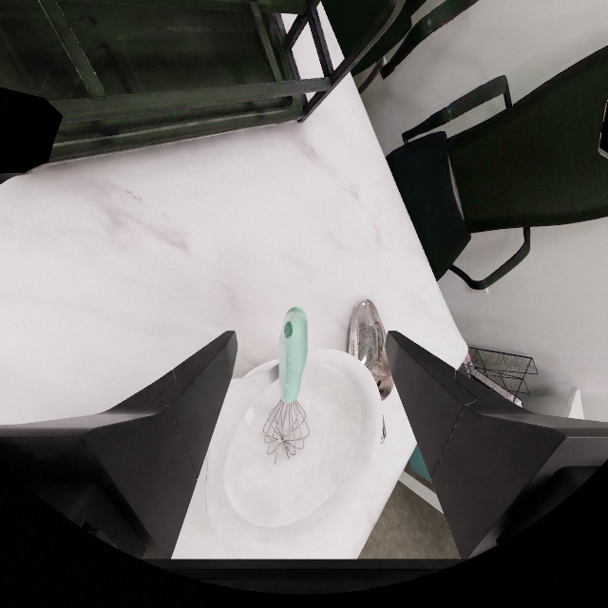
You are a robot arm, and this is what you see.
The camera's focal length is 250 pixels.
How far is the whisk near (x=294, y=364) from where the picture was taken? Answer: Roughly 0.196 m from the viewpoint.
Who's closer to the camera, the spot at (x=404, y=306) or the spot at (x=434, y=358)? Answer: That's the spot at (x=434, y=358).
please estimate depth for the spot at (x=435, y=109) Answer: Looks like 1.046 m.
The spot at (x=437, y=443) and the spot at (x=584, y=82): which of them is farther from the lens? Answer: The spot at (x=584, y=82) is further away.
